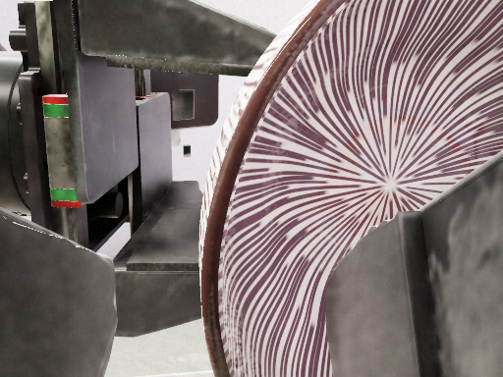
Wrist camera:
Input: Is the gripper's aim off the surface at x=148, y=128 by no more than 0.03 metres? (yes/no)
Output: no
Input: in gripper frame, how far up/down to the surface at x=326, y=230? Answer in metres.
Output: 0.021 down
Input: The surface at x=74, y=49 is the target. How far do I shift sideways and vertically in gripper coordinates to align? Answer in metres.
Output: 0.040 left; 0.016 up
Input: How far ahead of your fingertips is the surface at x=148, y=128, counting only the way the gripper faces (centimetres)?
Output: 12.1
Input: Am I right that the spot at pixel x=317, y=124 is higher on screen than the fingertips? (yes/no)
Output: yes
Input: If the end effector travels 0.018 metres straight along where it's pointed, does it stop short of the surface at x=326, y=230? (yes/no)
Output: yes
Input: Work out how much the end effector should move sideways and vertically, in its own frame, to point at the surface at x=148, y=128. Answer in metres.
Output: 0.033 left; 0.026 down
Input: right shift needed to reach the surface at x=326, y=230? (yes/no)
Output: yes
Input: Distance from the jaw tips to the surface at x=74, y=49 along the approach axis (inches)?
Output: 2.6
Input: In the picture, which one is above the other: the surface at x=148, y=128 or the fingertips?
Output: the surface at x=148, y=128
